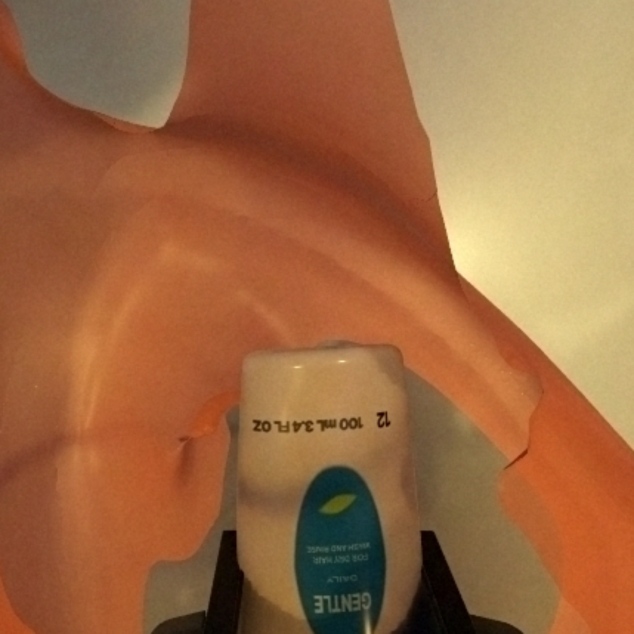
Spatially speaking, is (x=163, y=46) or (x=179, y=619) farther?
(x=163, y=46)

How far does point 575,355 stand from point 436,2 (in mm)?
153

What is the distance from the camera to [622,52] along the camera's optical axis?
209 mm

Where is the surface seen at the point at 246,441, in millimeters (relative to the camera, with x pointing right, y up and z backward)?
(-17, -30, -124)

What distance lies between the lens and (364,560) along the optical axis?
118 millimetres

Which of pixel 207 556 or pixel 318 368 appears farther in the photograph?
pixel 207 556

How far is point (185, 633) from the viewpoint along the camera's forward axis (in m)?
0.11

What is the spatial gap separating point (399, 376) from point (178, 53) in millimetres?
159

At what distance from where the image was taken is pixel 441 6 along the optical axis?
0.20 m

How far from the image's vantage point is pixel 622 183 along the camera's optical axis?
208mm

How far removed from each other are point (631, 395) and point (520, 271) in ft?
0.21

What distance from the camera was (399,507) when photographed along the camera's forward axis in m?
0.12

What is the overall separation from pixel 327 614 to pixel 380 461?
3.6 centimetres

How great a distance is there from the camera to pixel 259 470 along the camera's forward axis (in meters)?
0.12

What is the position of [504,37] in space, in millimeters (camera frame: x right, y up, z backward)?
(76, 114, -206)

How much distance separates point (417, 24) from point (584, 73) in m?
0.07

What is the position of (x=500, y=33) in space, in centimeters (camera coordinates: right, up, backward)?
(7.5, 11.6, -20.6)

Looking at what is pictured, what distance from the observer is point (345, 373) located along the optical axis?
119 mm

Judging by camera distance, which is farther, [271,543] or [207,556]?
[207,556]

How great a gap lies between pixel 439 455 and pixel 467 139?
0.13 meters

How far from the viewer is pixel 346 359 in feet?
0.39
